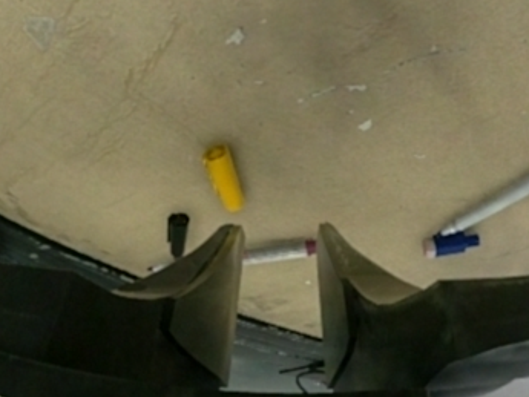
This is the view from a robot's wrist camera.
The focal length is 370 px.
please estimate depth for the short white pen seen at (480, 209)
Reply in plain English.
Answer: In this image, the depth of the short white pen seen at (480, 209) is roughly 201 mm.
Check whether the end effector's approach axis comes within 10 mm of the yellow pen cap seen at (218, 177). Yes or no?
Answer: No.
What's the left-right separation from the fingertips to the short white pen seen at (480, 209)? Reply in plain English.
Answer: The off-center distance of the short white pen seen at (480, 209) from the gripper centerline is 123 mm right.
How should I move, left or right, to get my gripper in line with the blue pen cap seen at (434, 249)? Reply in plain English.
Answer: In this image, the blue pen cap seen at (434, 249) sits on the gripper's right.
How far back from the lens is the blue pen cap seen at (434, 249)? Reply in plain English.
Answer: The blue pen cap seen at (434, 249) lies at roughly 228 mm from the camera.
